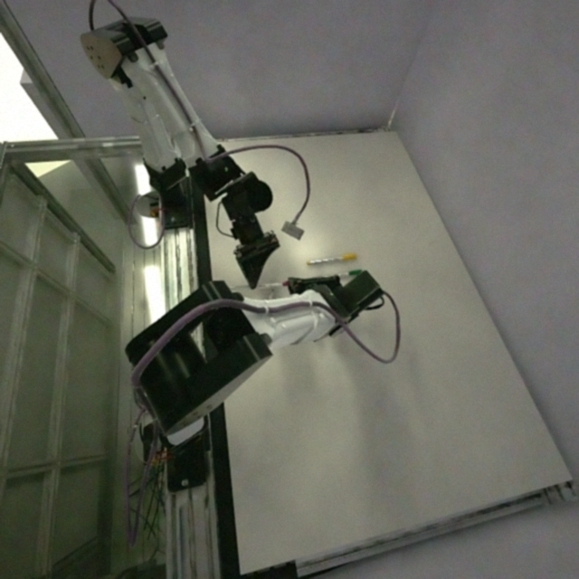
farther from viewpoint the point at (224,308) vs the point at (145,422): The point at (145,422)
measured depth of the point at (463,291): 0.809 metres
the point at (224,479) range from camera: 0.598 metres
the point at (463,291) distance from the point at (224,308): 0.748 metres
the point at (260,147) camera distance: 0.481 metres
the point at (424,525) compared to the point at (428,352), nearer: The point at (424,525)
